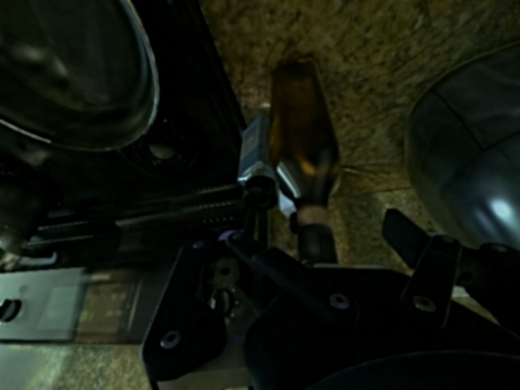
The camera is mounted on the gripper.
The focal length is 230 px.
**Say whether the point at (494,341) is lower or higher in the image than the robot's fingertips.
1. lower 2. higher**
1

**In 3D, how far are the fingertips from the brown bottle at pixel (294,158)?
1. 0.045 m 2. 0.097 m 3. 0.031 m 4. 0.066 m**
4

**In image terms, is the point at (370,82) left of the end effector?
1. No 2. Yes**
1

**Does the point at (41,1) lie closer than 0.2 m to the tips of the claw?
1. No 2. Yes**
1

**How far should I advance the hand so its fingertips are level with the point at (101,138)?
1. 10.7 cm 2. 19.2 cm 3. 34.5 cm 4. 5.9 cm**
2

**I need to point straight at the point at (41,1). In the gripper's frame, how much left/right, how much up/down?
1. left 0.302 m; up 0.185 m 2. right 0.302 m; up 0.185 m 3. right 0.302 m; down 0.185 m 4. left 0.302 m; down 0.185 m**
1

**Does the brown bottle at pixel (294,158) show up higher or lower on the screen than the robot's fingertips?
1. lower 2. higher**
2

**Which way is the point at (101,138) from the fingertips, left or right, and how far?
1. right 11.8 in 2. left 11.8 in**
2

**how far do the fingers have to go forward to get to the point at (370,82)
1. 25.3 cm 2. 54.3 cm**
1

